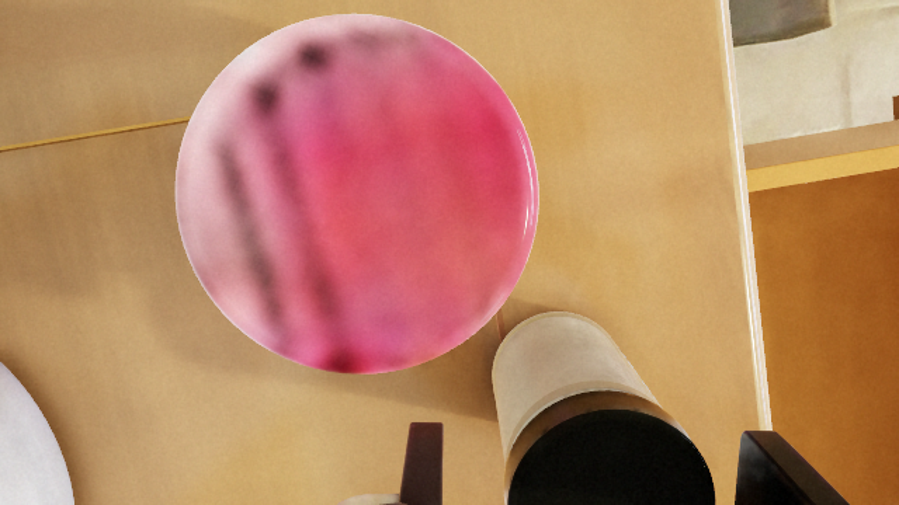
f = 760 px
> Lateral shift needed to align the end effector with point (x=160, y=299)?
126 millimetres left
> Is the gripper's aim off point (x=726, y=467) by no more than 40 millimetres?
no
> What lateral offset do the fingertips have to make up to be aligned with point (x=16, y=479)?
159 millimetres left
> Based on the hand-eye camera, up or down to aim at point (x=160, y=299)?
up
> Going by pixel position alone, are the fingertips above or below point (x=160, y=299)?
below
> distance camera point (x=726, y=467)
258 millimetres
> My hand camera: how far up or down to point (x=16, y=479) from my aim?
31 millimetres down
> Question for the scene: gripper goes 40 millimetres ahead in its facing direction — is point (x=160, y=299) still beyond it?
yes
